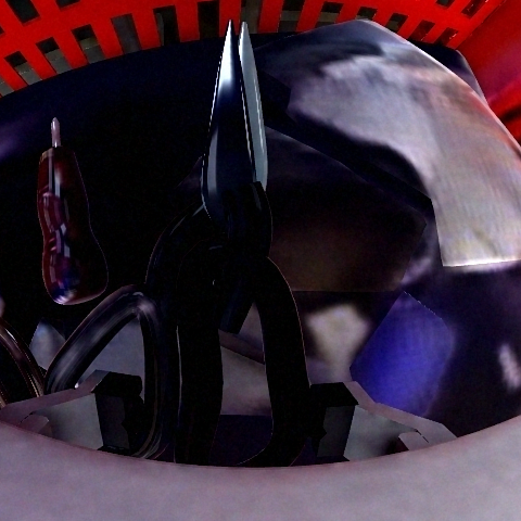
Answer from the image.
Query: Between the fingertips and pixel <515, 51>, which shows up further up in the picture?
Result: pixel <515, 51>
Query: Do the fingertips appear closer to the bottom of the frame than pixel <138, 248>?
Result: yes
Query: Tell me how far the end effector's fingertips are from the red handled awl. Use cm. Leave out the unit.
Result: 8
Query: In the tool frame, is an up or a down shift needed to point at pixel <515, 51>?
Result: up
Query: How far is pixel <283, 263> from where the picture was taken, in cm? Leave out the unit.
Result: 16
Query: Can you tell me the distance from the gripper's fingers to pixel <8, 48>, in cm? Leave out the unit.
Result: 26
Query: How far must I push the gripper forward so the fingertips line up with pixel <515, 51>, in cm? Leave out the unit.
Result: 5
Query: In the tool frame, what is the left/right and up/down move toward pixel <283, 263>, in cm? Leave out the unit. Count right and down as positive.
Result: (3, -4)
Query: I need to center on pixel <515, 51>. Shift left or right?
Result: right
